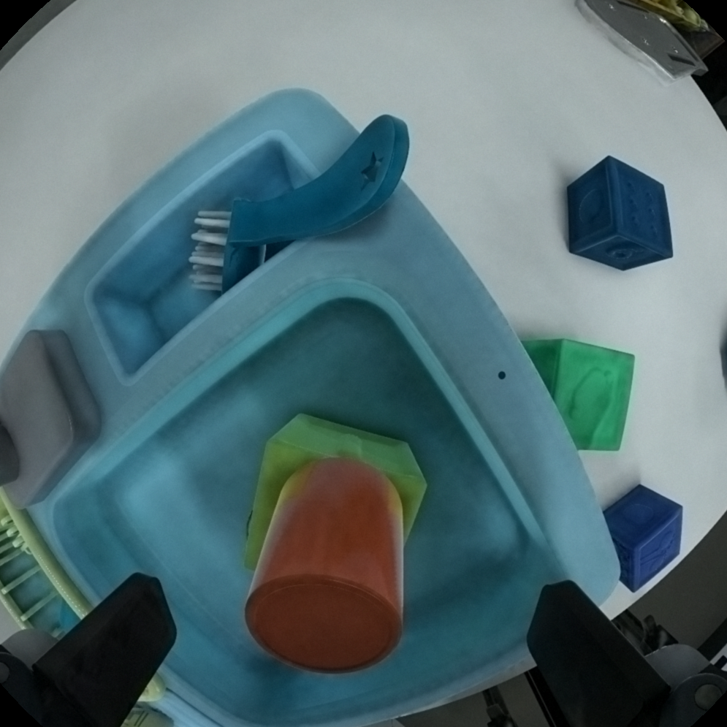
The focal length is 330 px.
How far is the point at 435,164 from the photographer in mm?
188

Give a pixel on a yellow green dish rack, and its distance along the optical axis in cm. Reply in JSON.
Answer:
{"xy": [48, 564], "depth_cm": 9.2}

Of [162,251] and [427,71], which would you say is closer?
[162,251]

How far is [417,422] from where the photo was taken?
0.502 ft

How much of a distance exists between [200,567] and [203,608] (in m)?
0.035

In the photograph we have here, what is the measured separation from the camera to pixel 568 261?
7.50 inches

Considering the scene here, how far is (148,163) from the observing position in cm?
18.7

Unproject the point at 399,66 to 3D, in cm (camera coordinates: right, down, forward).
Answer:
(2.7, -22.9, 18.4)

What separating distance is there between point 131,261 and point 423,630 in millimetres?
228

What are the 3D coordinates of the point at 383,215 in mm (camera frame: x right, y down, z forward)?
(6, -45, 95)

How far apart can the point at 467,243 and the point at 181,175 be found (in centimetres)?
16.1

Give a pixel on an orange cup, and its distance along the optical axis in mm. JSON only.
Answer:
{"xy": [308, 616], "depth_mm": 49}

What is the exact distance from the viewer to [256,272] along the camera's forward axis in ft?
0.313

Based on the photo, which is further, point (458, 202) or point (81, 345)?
point (458, 202)

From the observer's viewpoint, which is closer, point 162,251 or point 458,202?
point 162,251

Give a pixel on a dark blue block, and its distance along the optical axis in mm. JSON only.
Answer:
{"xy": [615, 234], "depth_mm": 140}

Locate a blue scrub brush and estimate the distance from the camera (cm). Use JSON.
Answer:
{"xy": [347, 194], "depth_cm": 8.6}

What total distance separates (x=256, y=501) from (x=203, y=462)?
2.81 inches

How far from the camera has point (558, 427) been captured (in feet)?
0.318

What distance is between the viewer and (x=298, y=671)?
150 millimetres

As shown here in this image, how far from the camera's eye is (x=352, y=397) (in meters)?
0.154

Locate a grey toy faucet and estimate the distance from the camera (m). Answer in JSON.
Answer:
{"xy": [48, 390], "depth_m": 0.081}
